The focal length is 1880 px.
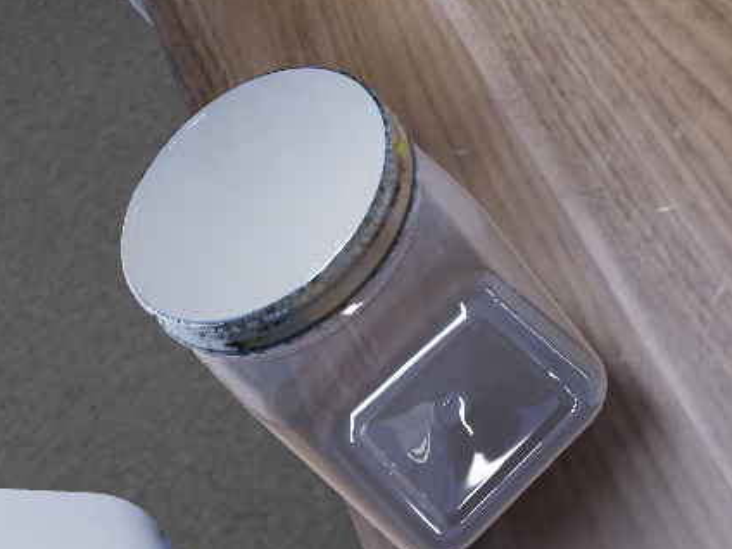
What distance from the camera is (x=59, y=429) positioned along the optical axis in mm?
1984

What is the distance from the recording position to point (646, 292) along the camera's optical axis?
58.8cm

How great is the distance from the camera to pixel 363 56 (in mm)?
714

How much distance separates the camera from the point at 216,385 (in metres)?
1.91

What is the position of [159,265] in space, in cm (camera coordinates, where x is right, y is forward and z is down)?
(-5.5, 50.6, -0.3)

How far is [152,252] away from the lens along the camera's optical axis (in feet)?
1.67

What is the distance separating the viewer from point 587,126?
0.64 metres

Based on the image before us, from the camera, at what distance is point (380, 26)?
719 millimetres

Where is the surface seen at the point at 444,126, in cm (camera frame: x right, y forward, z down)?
(2.8, 67.2, -5.3)

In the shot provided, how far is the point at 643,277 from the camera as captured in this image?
59.1cm

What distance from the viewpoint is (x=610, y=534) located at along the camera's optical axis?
1.794ft

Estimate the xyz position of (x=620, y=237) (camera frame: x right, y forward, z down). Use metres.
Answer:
(0.082, 0.605, -0.012)
